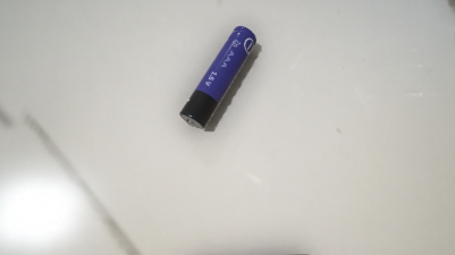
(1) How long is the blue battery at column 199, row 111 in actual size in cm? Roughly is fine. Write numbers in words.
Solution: four centimetres
